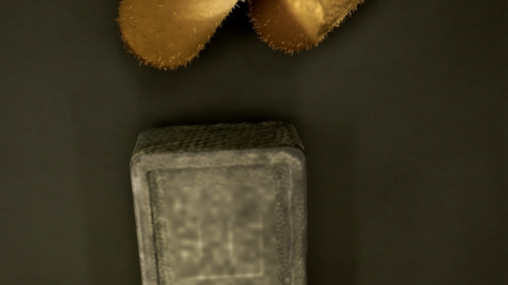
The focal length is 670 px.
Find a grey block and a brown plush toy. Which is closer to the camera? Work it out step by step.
Grey block: at (210, 215), depth ≈ 19.6 cm
Brown plush toy: at (153, 37), depth ≈ 17.6 cm
Depths: 17.6 < 19.6
Answer: brown plush toy
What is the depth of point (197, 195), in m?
0.19
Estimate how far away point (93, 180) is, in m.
0.23
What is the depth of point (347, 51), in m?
0.21
